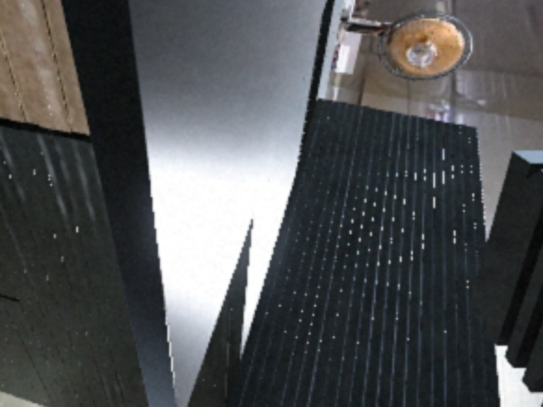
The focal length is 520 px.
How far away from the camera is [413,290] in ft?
2.440

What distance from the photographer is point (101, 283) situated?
1.901 feet

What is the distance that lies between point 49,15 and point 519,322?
36.3cm

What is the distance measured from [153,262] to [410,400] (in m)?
0.552

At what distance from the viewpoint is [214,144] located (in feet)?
0.643

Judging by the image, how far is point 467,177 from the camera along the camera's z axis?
3.031 feet

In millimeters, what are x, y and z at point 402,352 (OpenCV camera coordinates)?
(160, 186, 673)

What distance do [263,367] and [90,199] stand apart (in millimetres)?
303

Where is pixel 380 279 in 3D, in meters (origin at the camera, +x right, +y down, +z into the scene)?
(0.148, 0.107, 0.752)

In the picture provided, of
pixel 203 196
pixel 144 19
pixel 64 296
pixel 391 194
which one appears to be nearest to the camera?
pixel 144 19

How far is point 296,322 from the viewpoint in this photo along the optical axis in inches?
27.02

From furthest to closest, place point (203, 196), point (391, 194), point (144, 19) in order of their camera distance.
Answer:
point (391, 194) → point (203, 196) → point (144, 19)

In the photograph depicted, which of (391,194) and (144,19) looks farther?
(391,194)

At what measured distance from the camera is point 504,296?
0.230 feet

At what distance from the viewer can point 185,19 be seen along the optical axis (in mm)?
132

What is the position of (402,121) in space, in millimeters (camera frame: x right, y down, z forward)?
(242, -153, 1030)

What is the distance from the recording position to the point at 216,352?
635 mm

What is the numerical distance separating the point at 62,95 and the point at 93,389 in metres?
0.583

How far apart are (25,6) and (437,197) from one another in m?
0.704

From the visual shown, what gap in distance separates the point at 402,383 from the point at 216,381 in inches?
9.24

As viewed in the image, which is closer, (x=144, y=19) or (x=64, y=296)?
(x=144, y=19)

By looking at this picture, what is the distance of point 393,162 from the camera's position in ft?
3.081
